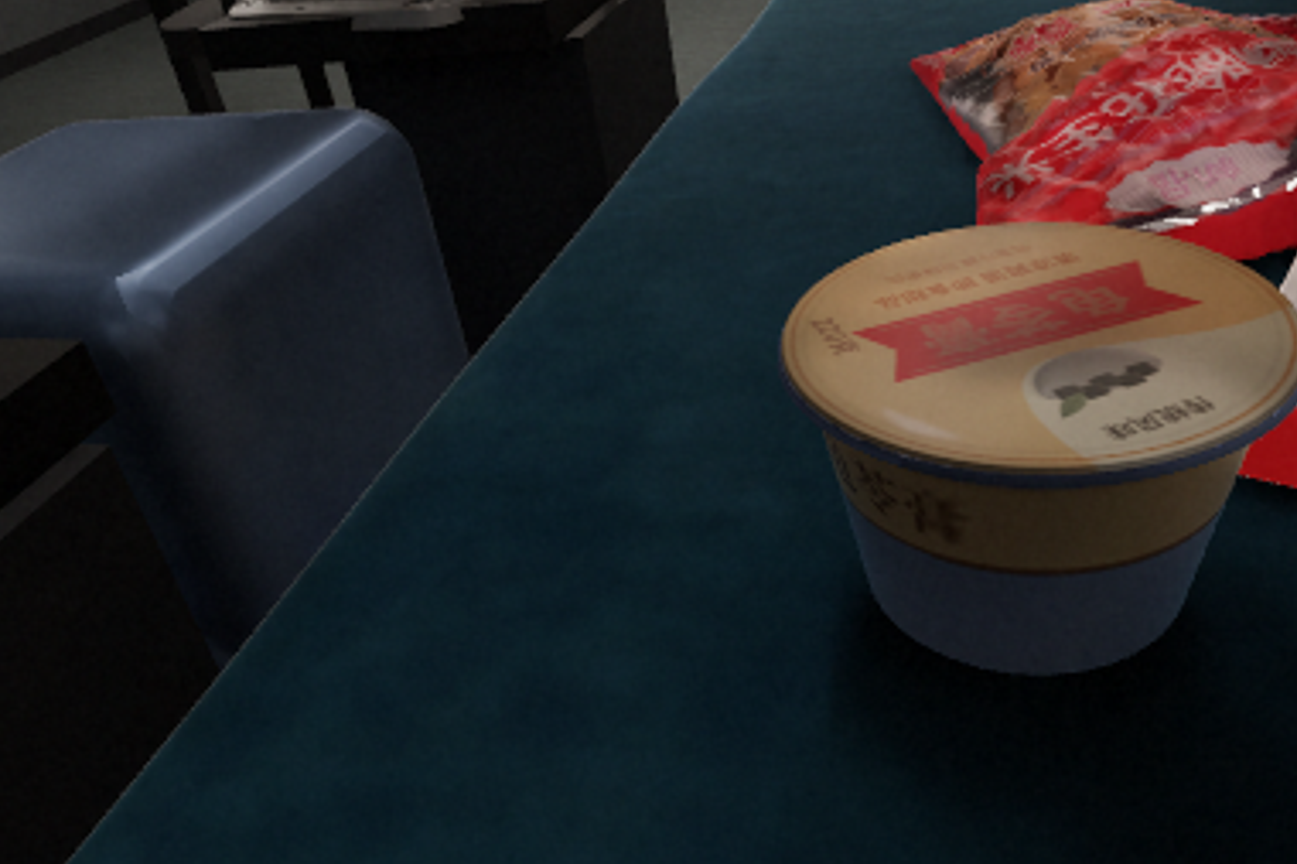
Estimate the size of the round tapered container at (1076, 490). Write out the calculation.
Real size ≈ 7.2 cm
Opposite edges: (806, 294), (1214, 530)
Apparent size = √((1214 - 806)² + (530 - 294)²) = 471 px
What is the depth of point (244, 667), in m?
0.21
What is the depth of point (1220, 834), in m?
0.15
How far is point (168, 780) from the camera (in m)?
0.19
